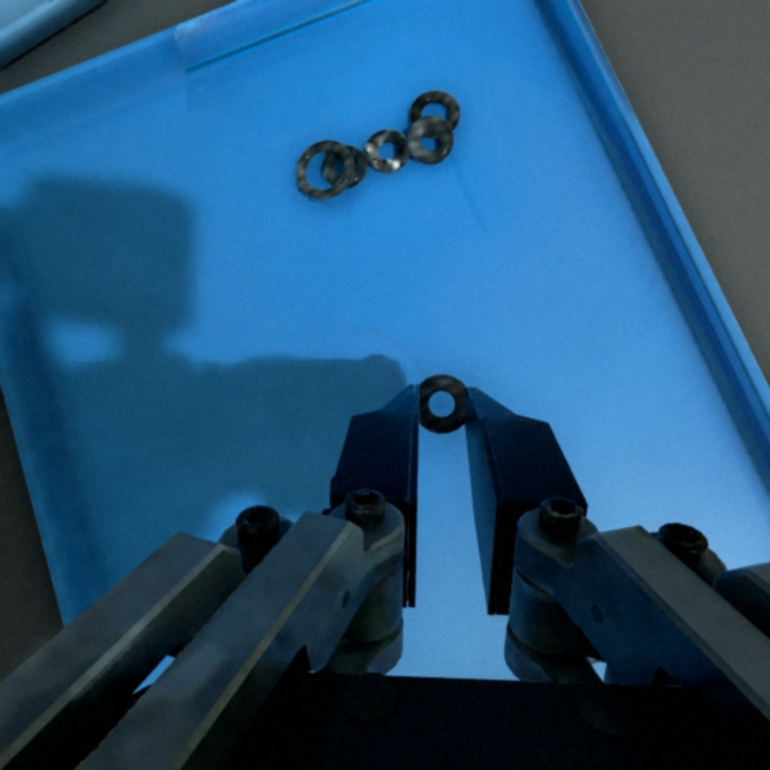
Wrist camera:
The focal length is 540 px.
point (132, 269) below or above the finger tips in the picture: above
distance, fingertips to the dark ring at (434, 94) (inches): 4.1
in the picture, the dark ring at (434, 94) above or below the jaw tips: above
